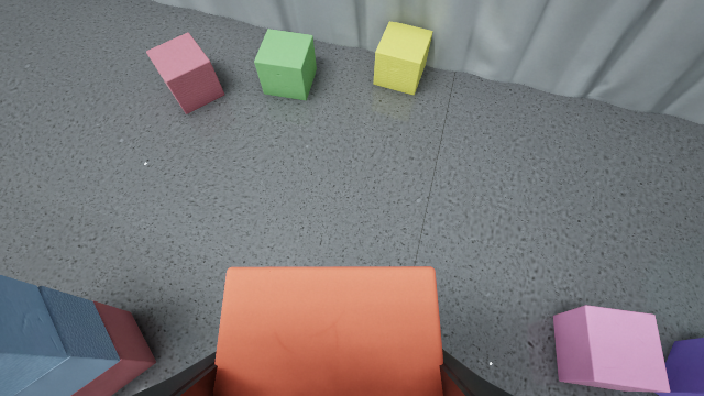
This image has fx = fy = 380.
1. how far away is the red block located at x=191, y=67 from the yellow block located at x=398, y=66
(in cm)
22.7 centimetres.
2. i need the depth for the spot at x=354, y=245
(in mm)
376 millimetres.
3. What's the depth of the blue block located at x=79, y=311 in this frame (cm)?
27.0 centimetres.
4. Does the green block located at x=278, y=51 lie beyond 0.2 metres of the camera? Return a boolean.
True
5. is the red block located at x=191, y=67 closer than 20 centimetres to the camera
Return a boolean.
False
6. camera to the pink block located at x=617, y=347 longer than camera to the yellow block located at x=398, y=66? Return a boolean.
False
